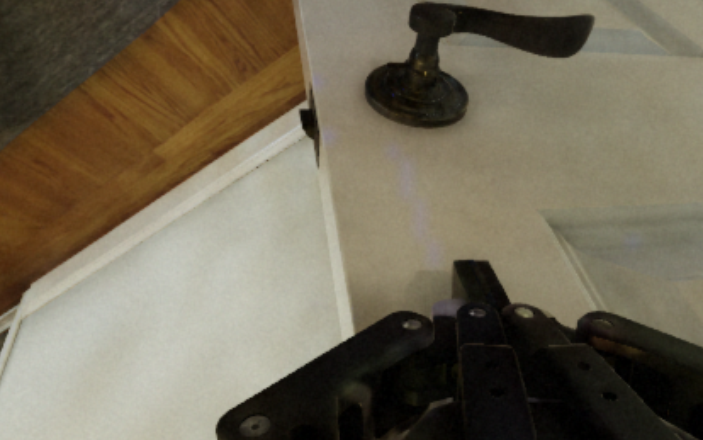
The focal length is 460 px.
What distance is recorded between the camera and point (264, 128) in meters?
1.368

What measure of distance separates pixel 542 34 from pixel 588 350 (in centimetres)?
20.7

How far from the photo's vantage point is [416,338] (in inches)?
4.36

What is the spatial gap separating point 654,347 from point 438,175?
0.476ft

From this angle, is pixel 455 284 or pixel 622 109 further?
pixel 622 109

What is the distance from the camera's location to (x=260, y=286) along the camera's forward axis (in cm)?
103.0

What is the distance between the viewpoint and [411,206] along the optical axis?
218 mm

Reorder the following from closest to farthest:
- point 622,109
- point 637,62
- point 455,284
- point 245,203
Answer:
point 455,284
point 622,109
point 637,62
point 245,203

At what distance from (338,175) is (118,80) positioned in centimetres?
118.9

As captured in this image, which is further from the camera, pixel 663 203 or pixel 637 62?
pixel 637 62

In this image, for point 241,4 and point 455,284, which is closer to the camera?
point 455,284

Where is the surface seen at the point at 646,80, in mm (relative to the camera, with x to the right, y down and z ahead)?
(226, -106, 336)

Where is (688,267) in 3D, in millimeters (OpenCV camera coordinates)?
(165, 23, 212)

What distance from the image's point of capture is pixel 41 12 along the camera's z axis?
1069mm

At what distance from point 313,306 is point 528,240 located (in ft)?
2.408

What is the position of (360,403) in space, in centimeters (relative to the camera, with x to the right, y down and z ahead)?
(0.2, 4.1, 10.1)

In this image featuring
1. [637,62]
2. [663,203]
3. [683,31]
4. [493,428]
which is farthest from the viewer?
[683,31]

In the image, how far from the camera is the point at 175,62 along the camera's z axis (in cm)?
119.5

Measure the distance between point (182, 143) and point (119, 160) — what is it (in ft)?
0.623

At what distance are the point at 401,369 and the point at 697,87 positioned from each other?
0.364 meters

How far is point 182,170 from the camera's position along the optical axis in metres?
1.449

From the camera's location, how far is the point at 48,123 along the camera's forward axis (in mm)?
1273

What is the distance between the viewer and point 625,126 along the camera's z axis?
0.287 m
